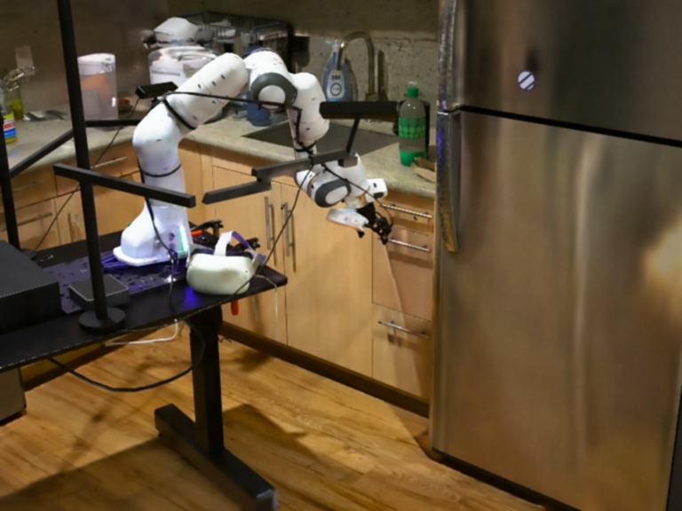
Input: What's the z-distance of point 261,138 from the camera? Tell me briefly.
Output: It's 364 cm away.
Input: How far is the lidded container at 88,66 from where the picture was taken? Tell me briefly.
Output: Roughly 360 cm.
Input: Is the faucet at 373,95 farther from the camera than the white vr headset at 208,267? Return a boolean.
Output: true
